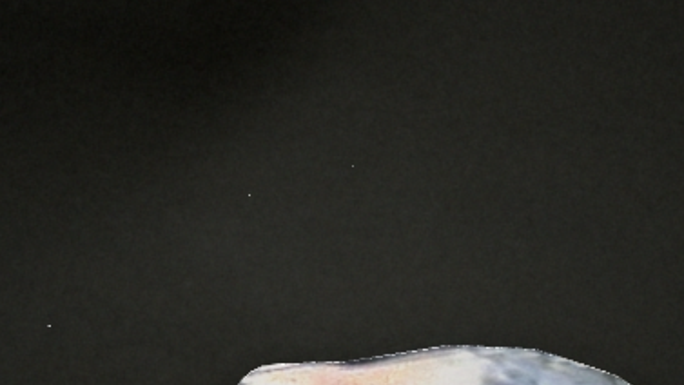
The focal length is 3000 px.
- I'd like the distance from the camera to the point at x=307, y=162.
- The point at x=307, y=162 lies at roughly 105.8 centimetres from the camera.
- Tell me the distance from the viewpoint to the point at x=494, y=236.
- The point at x=494, y=236 sits 102.9 centimetres from the camera.
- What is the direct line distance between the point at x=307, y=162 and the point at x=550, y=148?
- In the real scene, the point at x=307, y=162 and the point at x=550, y=148 are separated by 8.7 centimetres, point to point.
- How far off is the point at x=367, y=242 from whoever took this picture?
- Seen from the camera, the point at x=367, y=242 lies at a depth of 102.6 centimetres.
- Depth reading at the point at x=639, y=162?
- From the look of it, the point at x=639, y=162 is 106.2 centimetres from the camera.
